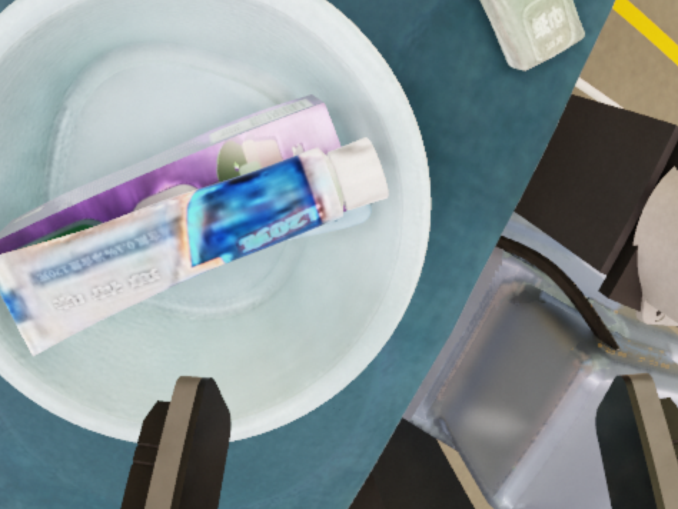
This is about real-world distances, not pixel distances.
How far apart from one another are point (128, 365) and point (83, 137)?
5.34 inches

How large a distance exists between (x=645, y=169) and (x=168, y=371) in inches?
15.44

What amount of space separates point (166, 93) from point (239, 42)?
5.7 cm

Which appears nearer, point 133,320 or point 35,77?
point 35,77

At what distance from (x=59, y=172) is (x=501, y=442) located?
0.465m

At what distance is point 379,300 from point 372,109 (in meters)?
0.101

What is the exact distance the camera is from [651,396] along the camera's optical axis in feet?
0.317

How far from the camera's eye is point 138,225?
0.765 ft

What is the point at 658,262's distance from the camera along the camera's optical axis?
388mm

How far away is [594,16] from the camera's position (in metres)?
0.331

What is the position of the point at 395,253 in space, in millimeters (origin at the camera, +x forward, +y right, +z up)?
(282, 29, 0)

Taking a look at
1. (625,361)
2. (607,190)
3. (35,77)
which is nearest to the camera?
(35,77)

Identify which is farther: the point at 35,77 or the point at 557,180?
the point at 557,180

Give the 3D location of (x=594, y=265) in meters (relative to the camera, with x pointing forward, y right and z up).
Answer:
(0.432, 0.214, -0.011)

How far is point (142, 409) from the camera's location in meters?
0.296

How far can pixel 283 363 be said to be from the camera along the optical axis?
321mm

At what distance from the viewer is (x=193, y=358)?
1.094 feet

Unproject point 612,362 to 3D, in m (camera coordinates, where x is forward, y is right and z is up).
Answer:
(0.462, 0.250, -0.104)

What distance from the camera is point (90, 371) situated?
0.973ft

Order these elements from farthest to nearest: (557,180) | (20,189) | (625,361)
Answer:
(557,180), (625,361), (20,189)

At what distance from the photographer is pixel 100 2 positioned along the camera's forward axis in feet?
0.689

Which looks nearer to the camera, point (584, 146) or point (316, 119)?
point (316, 119)

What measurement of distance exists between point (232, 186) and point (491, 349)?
43.4cm
